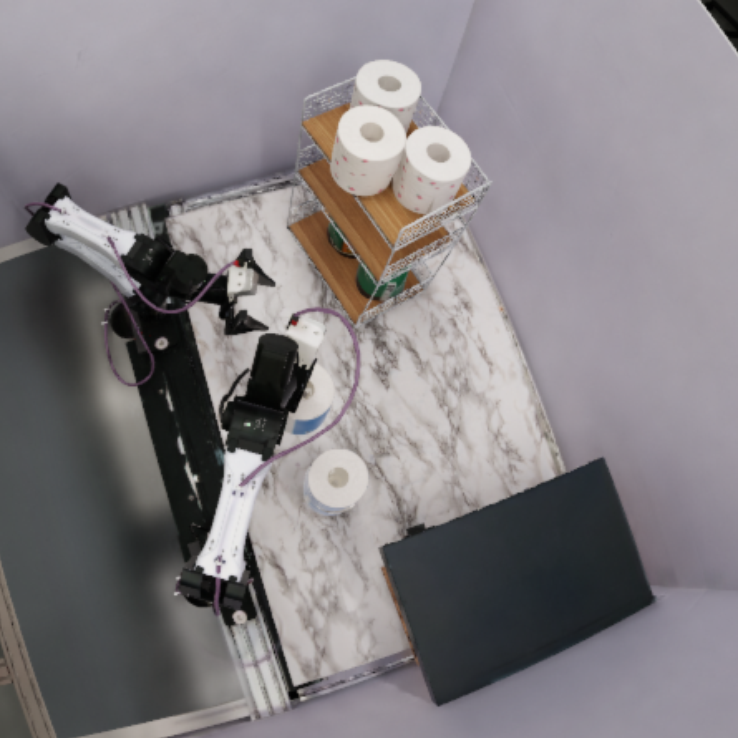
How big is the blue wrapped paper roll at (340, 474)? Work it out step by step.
Real size ≈ 12.0 cm
Opposite edges: (313, 502), (359, 456)
Size in the image = √((359 - 313)² + (502 - 456)²) = 65 px
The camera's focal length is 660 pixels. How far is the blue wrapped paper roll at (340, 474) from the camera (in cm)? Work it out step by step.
Distance from the camera = focal length · real size / size in the image = 660 · 12.0 / 65 = 121.8 cm
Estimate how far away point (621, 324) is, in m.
1.051
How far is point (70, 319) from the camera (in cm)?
146.1
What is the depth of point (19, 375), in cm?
142.5
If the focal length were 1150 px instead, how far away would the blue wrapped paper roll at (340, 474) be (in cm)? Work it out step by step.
Distance from the camera = focal length · real size / size in the image = 1150 · 12.0 / 65 = 212.3 cm
